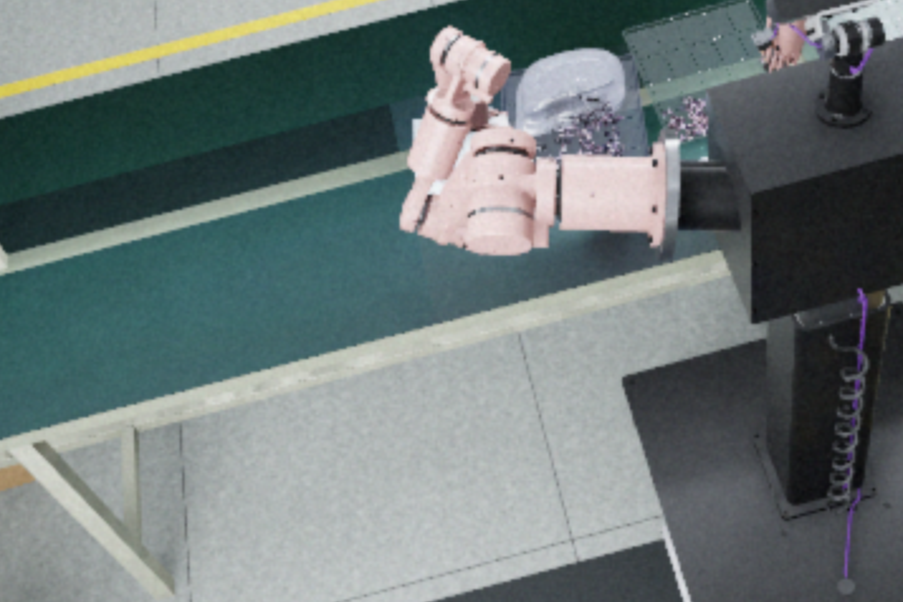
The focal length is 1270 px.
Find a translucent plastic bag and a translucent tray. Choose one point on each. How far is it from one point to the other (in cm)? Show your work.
Translucent plastic bag: pixel (598, 84), depth ≈ 221.9 cm
Translucent tray: pixel (633, 135), depth ≈ 222.2 cm
Offset in the image plane ≈ 10.7 cm
Depth offset = 222.2 − 221.9 = 0.3 cm
Straight-line distance = √(offset in the image plane² + depth offset²) = √(10.7² + 0.3²) = 10.7 cm
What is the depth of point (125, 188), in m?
2.313
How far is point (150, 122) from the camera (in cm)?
240.5
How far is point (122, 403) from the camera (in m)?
2.036
